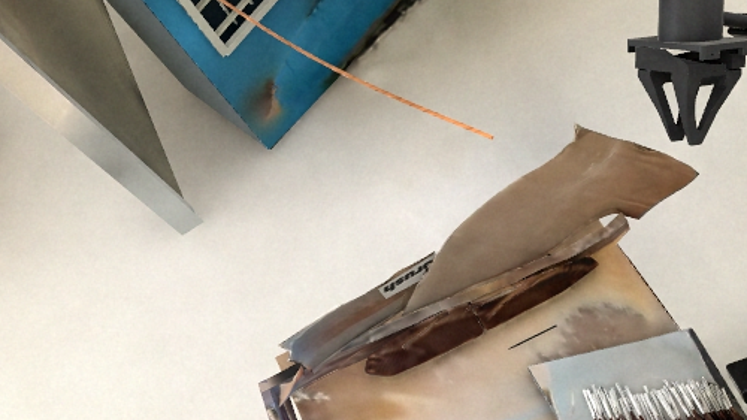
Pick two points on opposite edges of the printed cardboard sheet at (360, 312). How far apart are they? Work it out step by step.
True size ≈ 21.6 cm
Opposite edges: (292, 361), (430, 264)
Apparent size = √((430 − 292)² + (361 − 264)²) = 169 px
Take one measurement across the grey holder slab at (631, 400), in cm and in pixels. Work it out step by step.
True size ≈ 19.5 cm
Opposite edges: (555, 418), (724, 379)
Apparent size = √((724 − 555)² + (418 − 379)²) = 173 px
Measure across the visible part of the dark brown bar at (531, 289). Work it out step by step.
True size ≈ 16.4 cm
Opposite edges: (478, 316), (594, 258)
Apparent size = √((594 − 478)² + (316 − 258)²) = 130 px
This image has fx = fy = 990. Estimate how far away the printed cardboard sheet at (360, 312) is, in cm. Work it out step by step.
Depth = focal length × true size / apparent size = 990 × 21.6 / 169 = 126.5 cm
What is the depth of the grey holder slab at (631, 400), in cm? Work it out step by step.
Depth = focal length × true size / apparent size = 990 × 19.5 / 173 = 111.6 cm
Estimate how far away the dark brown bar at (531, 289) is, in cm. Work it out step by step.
Depth = focal length × true size / apparent size = 990 × 16.4 / 130 = 124.9 cm
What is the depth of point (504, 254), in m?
1.26
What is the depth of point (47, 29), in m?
2.18
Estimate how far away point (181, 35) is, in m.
2.01
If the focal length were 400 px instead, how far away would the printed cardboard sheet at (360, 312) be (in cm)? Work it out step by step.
Depth = focal length × true size / apparent size = 400 × 21.6 / 169 = 51.1 cm
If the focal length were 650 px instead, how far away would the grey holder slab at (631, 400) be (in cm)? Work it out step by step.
Depth = focal length × true size / apparent size = 650 × 19.5 / 173 = 73.3 cm
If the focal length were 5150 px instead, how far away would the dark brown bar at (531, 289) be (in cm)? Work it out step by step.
Depth = focal length × true size / apparent size = 5150 × 16.4 / 130 = 649.7 cm
